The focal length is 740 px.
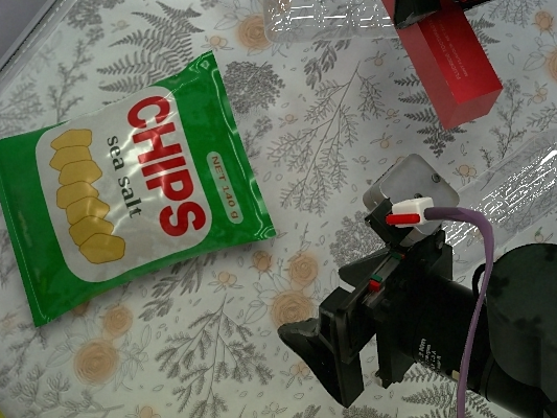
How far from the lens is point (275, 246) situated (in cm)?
69.8

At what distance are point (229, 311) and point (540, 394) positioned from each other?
33.4 cm

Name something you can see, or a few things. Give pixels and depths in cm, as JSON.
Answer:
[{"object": "red toothpaste box", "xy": [446, 65], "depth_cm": 58.7}]

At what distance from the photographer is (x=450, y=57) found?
58.9cm

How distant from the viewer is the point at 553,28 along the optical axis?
74.5 cm

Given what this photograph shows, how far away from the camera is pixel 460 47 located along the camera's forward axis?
59.2 cm

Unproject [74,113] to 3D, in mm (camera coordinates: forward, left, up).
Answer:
(746, 204, 96)

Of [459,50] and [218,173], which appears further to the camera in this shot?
[218,173]

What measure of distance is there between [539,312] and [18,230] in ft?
1.570

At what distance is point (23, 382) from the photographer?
2.215ft

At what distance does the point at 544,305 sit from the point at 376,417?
12.65 inches

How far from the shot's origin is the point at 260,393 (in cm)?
66.1

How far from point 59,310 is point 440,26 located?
40.9cm

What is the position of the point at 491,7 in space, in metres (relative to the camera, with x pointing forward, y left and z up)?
(0.755, -0.218, 0.206)

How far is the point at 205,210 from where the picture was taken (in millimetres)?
644

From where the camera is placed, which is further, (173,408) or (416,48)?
(173,408)

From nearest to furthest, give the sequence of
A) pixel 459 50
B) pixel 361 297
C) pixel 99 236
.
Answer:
pixel 361 297, pixel 459 50, pixel 99 236

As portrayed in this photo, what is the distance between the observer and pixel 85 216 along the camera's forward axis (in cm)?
62.9
